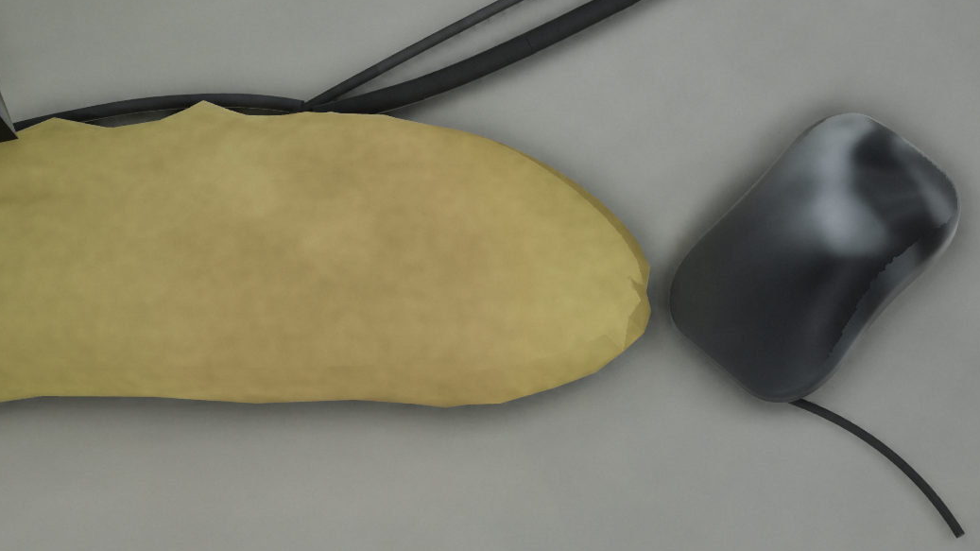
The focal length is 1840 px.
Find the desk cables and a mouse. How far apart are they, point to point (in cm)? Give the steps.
Desk cables: at (416, 88), depth ≈ 62.9 cm
Mouse: at (855, 176), depth ≈ 57.1 cm
Difference in the image plane ≈ 14.5 cm
Depth difference = 62.9 - 57.1 = 5.8 cm
Straight-line distance = √(difference in the image plane² + depth difference²) = √(14.5² + 5.8²) = 15.6 cm
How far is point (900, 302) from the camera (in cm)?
59.0
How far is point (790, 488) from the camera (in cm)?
56.6
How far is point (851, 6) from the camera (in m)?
0.639
